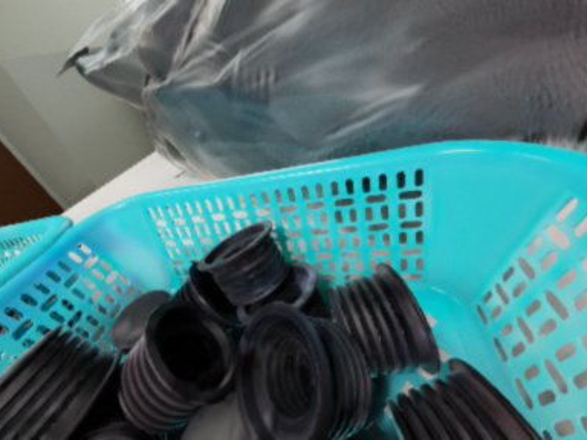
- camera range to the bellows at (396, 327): 0.078 metres
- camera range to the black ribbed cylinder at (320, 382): 0.055 metres
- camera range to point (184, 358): 0.093 metres
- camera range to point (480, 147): 0.092 metres
